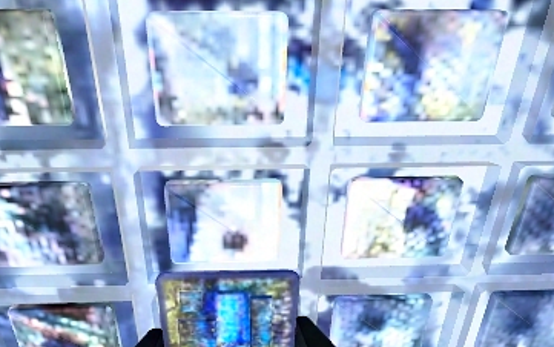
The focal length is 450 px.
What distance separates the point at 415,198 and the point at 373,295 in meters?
0.037

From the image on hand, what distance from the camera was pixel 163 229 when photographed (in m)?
0.128

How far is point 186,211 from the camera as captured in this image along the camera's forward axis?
0.123 metres

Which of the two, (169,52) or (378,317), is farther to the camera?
(378,317)

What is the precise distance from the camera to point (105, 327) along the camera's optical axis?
0.448ft

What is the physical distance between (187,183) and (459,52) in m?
0.075

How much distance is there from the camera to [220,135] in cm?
11.9

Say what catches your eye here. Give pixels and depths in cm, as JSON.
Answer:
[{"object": "blue circuit board", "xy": [255, 303], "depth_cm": 9.8}]

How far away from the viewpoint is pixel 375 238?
0.434ft

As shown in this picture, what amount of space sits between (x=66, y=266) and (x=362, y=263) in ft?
0.299

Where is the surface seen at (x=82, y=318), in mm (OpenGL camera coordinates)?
(-62, -46, -134)

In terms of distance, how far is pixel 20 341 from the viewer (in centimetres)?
13.6

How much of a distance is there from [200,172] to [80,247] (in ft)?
0.136

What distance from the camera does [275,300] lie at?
0.330 feet

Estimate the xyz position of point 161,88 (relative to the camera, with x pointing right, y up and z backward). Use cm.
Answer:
(-2.8, 2.0, -11.0)

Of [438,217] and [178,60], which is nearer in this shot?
[178,60]

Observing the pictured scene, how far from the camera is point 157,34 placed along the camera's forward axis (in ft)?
0.345
